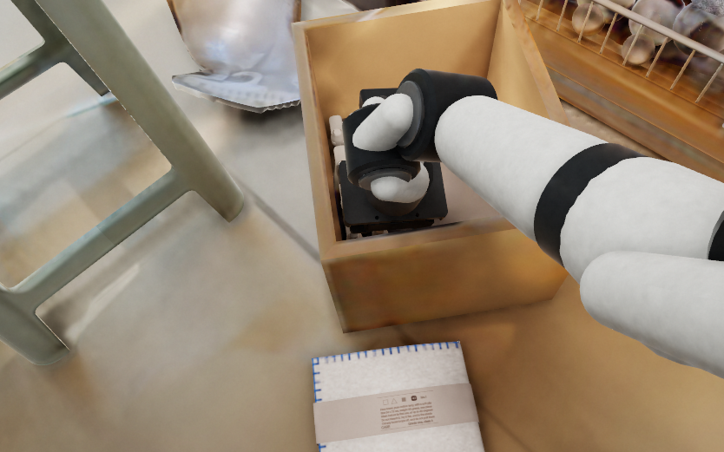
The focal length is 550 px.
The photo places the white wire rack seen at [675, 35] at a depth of 58 cm.
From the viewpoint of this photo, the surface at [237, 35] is 88 cm away.
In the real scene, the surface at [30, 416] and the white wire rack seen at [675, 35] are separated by 83 cm, point to point.
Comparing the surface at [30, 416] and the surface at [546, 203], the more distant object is the surface at [30, 416].
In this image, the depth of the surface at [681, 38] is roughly 58 cm.
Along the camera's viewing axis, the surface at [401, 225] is 55 cm out.
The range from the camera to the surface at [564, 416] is 58 cm.
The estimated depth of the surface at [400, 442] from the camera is 55 cm.
